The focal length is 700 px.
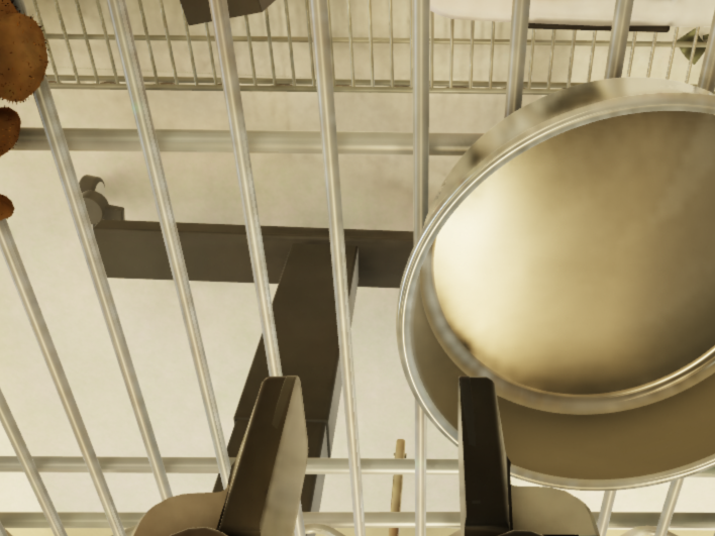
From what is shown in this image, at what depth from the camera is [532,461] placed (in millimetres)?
168

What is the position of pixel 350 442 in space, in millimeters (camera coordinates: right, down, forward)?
(-2, 52, 204)

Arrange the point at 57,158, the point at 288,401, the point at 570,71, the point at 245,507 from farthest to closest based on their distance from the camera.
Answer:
the point at 570,71, the point at 57,158, the point at 288,401, the point at 245,507

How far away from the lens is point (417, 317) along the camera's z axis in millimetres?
162

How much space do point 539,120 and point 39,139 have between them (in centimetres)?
11.1

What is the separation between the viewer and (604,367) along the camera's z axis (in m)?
0.181

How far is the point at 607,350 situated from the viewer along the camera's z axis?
0.178m

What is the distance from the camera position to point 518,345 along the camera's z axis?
0.589ft

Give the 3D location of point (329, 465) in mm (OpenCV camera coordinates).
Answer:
(-8, 62, 216)

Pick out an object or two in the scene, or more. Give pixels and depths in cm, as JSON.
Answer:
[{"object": "silver pot", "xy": [664, 227], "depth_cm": 15.9}]

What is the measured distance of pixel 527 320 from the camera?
17.5cm

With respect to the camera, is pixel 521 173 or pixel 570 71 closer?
pixel 521 173

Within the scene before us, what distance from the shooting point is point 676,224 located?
159mm

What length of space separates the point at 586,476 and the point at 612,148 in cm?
7.9

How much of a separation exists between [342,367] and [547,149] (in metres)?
0.079

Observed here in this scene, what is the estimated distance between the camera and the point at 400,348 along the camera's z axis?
0.148m

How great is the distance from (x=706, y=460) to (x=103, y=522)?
0.211 meters
